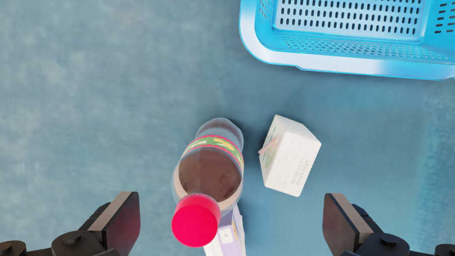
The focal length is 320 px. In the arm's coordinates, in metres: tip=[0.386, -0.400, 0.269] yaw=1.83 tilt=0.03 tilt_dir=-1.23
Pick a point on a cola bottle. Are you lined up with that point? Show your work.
Cola bottle: at (212, 142)
Spot straight below the gripper: (239, 112)
Error right in the image ≈ -0.022 m
Error up in the image ≈ -0.006 m
Image right, in the arm's axes = (cos(yaw), sin(yaw)) = (cos(1.83), sin(1.83)) = (-0.256, 0.967)
Image up, in the arm's axes = (-sin(yaw), cos(yaw)) = (-0.967, -0.256)
Move = error right × image right + error up × image up = -0.022 × (-0.256, 0.967) + (-0.006) × (-0.967, -0.256) = (0.011, -0.020) m
New position = tip + move = (0.386, -0.400) + (0.011, -0.020) = (0.397, -0.420) m
Distance to move = √(0.011² + (-0.020)²) = 0.023 m
Lined up (within 0.02 m)? 0.023 ≥ 0.02, so no
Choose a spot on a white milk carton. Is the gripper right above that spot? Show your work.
White milk carton: at (282, 145)
Spot straight below the gripper: (239, 112)
Error right in the image ≈ 0.047 m
Error up in the image ≈ -0.017 m
Image right, in the arm's axes = (cos(yaw), sin(yaw)) = (cos(1.83), sin(1.83)) = (-0.256, 0.967)
Image up, in the arm's axes = (-sin(yaw), cos(yaw)) = (-0.967, -0.256)
Move = error right × image right + error up × image up = 0.047 × (-0.256, 0.967) + (-0.017) × (-0.967, -0.256) = (0.004, 0.050) m
New position = tip + move = (0.386, -0.400) + (0.004, 0.050) = (0.390, -0.350) m
Distance to move = √(0.004² + 0.050²) = 0.050 m
Lined up (within 0.02 m)? 0.050 ≥ 0.02, so no
